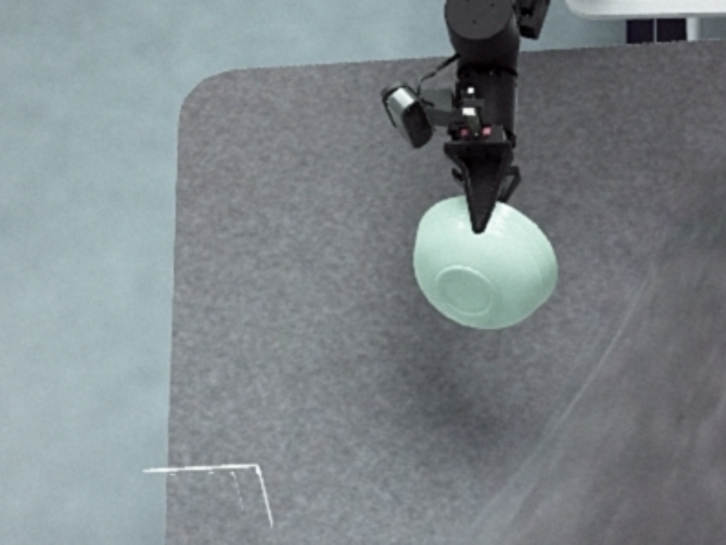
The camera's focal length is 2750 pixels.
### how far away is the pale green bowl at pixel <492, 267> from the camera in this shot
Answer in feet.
About 8.1 feet.

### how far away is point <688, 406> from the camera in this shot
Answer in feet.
About 8.5 feet.

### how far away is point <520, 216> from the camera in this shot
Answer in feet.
About 8.1 feet.

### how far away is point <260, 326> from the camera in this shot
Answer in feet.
About 8.8 feet.

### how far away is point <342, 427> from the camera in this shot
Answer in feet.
About 8.6 feet.

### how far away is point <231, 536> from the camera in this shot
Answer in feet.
About 8.4 feet.

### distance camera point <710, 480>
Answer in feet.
About 8.4 feet.

